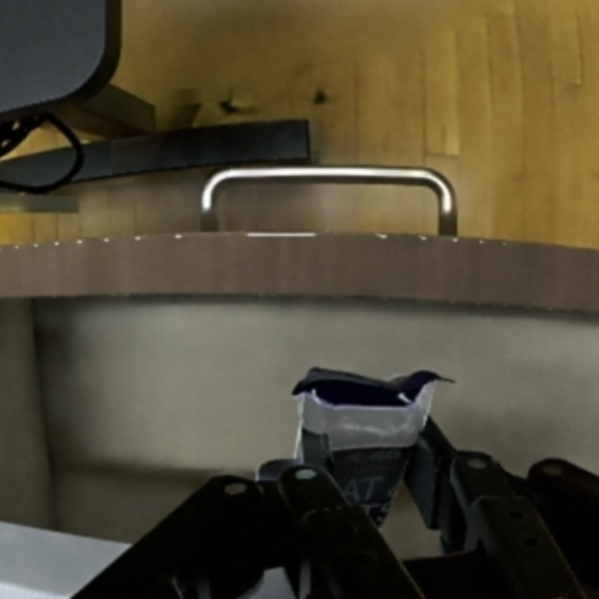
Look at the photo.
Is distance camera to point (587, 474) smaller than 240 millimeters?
Yes.
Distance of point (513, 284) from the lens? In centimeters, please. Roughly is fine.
About 15 centimeters from the camera.
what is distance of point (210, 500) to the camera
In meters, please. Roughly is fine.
About 0.11 meters from the camera.
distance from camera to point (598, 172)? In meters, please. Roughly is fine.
Somewhere near 0.89 meters.
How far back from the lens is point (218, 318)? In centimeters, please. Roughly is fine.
29 centimeters.
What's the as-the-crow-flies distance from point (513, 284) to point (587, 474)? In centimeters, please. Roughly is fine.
Just about 6 centimeters.
